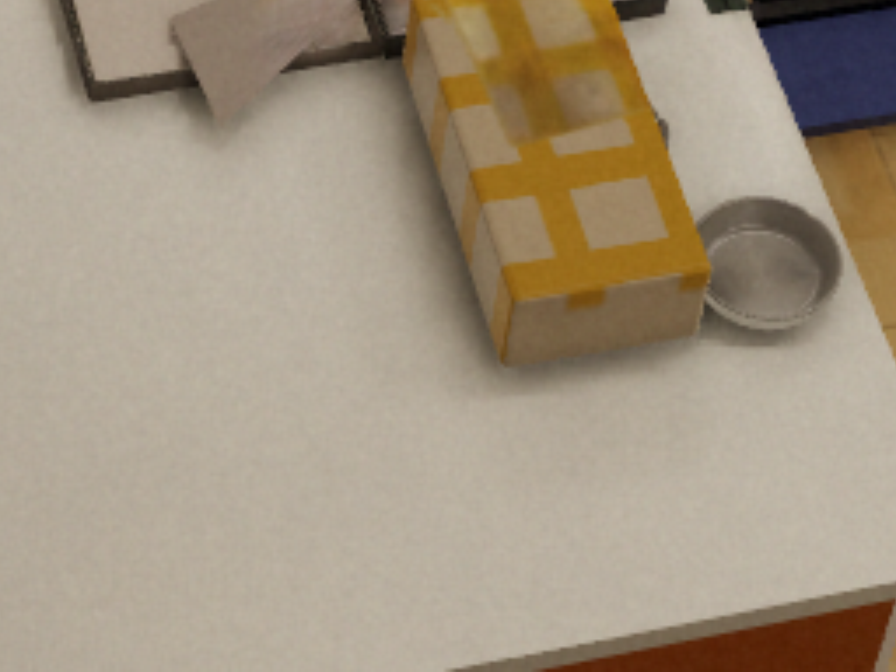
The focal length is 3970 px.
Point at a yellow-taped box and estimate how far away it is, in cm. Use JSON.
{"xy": [593, 201], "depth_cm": 221.1}
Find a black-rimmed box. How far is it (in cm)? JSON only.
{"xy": [624, 8], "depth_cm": 238.2}
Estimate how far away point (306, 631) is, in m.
2.071
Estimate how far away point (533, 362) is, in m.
2.202
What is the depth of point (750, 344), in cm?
223.7
